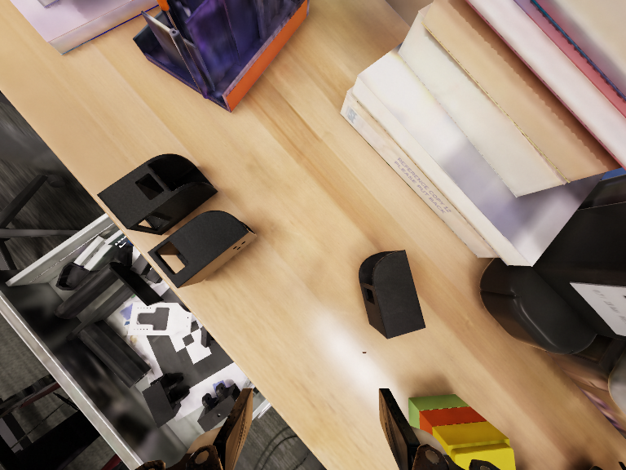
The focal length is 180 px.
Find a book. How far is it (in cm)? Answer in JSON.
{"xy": [546, 49], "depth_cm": 12.4}
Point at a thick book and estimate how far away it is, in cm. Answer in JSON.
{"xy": [519, 161], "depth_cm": 18.1}
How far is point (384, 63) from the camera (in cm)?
20.5
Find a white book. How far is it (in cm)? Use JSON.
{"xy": [407, 107], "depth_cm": 20.1}
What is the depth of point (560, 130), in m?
0.149
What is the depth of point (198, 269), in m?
0.171
